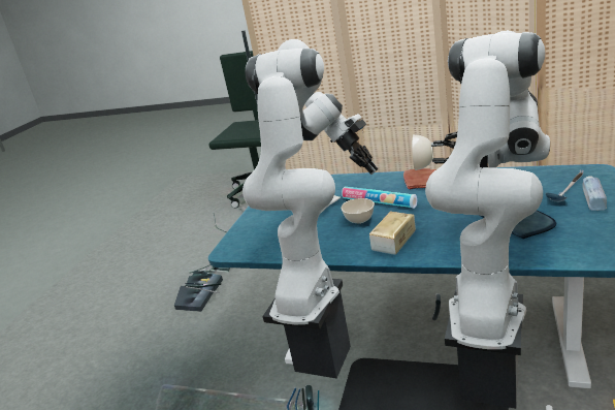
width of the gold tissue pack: 0.1 metres
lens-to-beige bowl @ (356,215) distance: 1.9 metres
